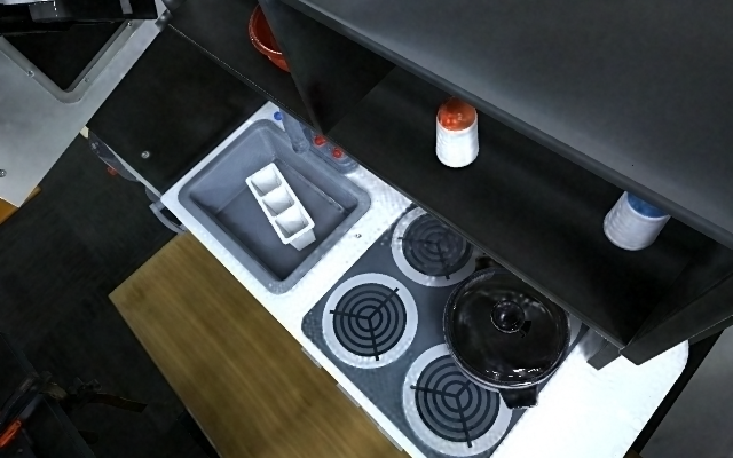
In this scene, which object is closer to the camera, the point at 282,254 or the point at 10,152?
the point at 10,152

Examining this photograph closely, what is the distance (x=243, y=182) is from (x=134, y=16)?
45.5 cm

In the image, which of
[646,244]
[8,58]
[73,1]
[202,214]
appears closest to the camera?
[73,1]

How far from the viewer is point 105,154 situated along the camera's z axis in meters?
0.73

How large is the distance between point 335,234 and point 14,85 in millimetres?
366

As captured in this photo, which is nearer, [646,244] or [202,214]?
[646,244]

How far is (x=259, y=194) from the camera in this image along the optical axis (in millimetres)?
700

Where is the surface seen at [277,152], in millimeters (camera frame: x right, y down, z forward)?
(-145, -125, 759)

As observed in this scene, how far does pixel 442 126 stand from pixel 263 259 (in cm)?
42.8

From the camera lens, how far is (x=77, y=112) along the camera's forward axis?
48.3 cm

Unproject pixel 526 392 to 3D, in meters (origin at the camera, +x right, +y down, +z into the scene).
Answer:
(0.152, 0.155, 0.440)

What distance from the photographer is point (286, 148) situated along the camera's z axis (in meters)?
0.71

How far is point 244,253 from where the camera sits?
24.69 inches

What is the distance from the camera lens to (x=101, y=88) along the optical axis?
0.50 meters

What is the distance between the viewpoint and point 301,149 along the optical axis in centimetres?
55.6

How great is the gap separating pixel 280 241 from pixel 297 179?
11.2 cm

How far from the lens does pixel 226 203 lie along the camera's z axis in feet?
2.48
